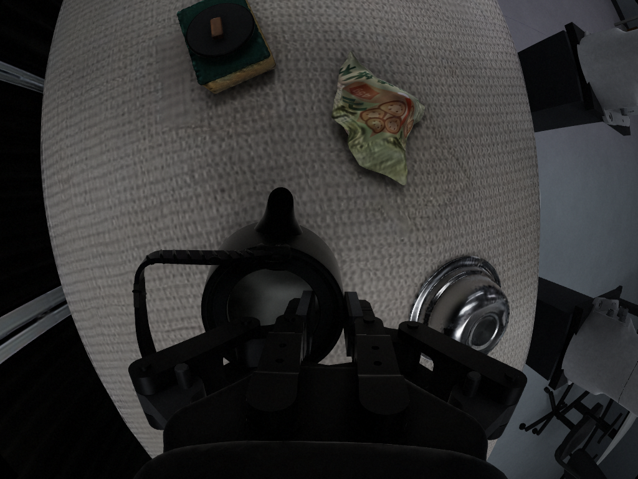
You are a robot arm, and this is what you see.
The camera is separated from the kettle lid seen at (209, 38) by 16.8 centimetres.
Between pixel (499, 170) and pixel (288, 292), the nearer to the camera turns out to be pixel (288, 292).
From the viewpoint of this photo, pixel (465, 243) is 26.1 centimetres away.
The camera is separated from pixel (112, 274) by 22.3 centimetres.
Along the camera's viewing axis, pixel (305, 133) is 22.6 centimetres out.
